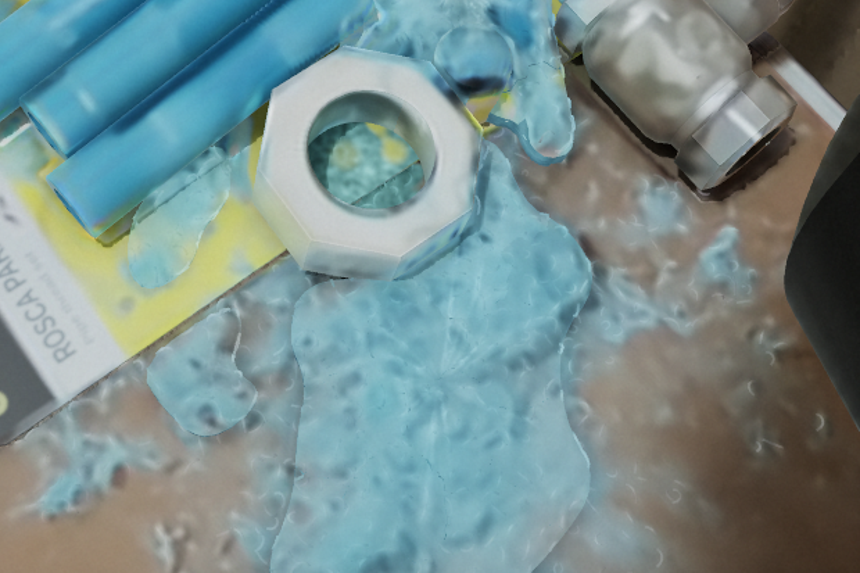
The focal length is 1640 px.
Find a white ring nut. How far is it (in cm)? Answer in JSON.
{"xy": [343, 225], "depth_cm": 41.9}
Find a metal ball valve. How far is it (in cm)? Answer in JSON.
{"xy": [645, 38], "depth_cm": 43.9}
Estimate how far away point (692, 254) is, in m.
0.454
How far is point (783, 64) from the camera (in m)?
0.481
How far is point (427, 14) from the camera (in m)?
0.448
